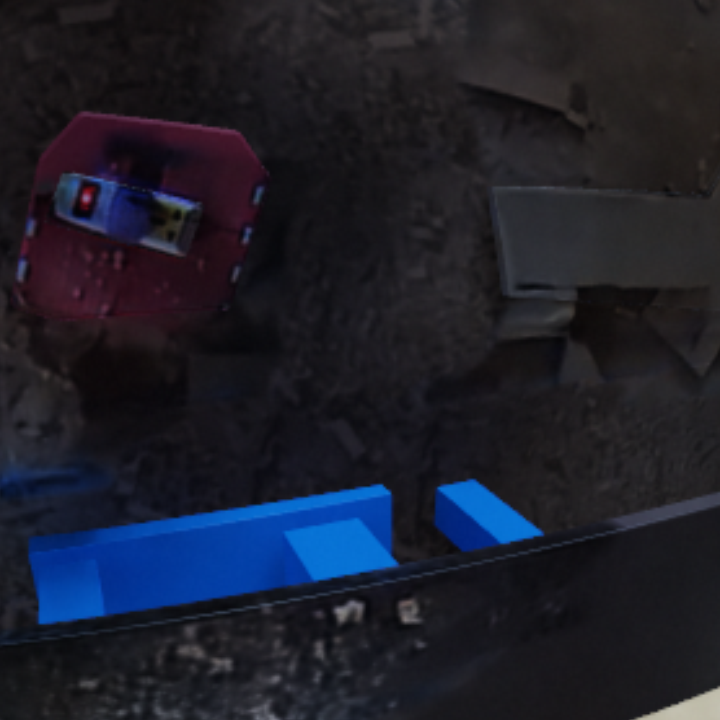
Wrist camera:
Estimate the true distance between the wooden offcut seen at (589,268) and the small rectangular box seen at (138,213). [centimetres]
approx. 63.6 cm
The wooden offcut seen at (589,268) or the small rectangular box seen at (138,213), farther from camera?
the wooden offcut
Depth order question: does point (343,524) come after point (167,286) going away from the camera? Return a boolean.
true
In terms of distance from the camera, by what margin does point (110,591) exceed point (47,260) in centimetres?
approx. 23.8 cm
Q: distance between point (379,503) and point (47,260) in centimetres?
approx. 53.2 cm
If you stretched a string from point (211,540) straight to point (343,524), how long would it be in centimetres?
approx. 16.4 cm
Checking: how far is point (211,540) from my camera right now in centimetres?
approx. 94.7 cm
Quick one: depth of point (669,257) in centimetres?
approx. 112.1 cm
